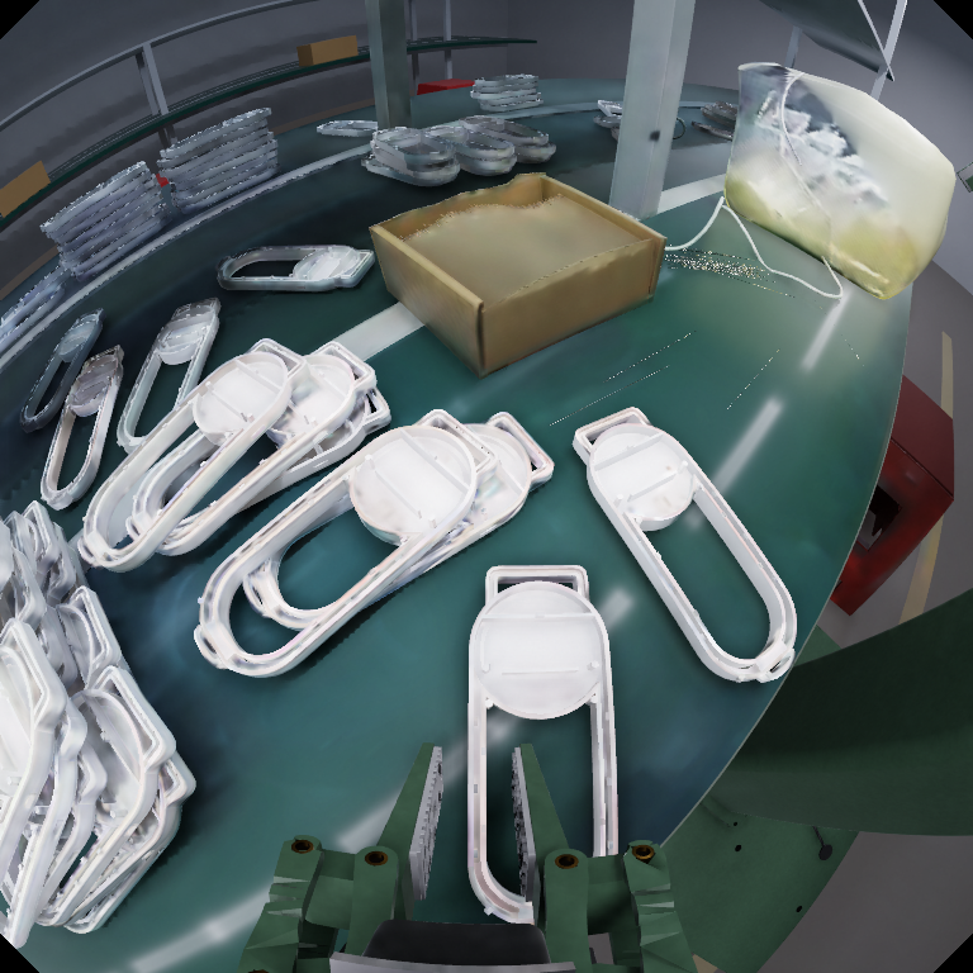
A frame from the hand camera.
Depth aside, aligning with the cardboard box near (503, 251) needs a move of one inch right and eleven inches up.
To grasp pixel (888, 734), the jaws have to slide right.
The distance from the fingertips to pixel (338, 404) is eight inches.
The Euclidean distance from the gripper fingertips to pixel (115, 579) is ten inches.
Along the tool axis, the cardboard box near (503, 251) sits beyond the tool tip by five inches.
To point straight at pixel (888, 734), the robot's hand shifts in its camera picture down.
